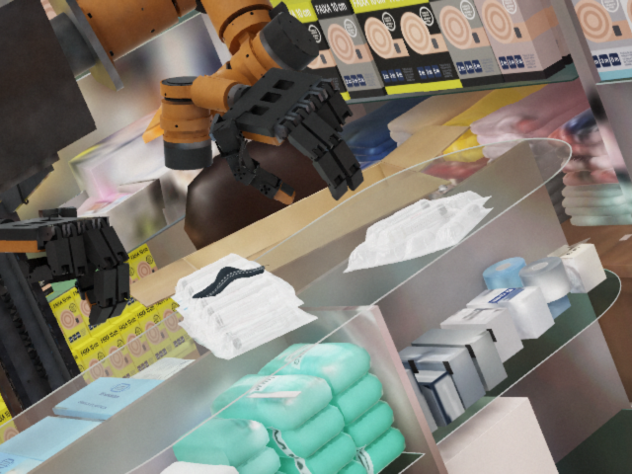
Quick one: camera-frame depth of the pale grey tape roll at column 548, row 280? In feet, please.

11 ft

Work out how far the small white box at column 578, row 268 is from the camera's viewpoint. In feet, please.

11 ft

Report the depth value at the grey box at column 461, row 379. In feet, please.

10 ft

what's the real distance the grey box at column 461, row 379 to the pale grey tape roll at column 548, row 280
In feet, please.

1 ft

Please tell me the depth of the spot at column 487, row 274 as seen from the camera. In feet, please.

11 ft

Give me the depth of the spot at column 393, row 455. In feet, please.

10 ft

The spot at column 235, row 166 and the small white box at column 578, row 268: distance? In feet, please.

2 ft

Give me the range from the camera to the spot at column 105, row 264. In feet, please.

9 ft

